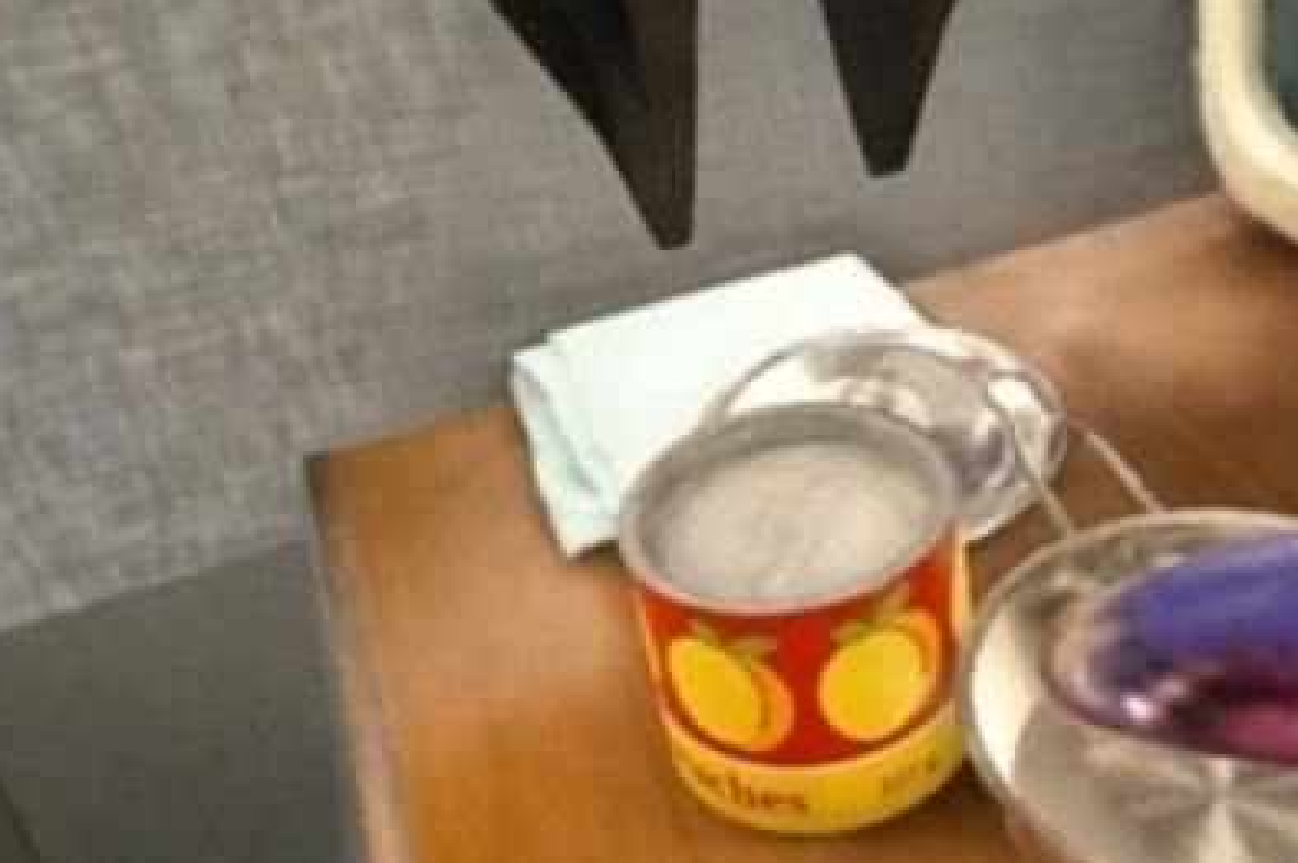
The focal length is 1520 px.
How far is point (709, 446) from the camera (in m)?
0.309
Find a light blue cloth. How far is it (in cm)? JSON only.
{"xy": [601, 443], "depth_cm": 40.0}
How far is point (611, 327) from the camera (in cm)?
43.2
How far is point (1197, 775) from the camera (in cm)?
27.9
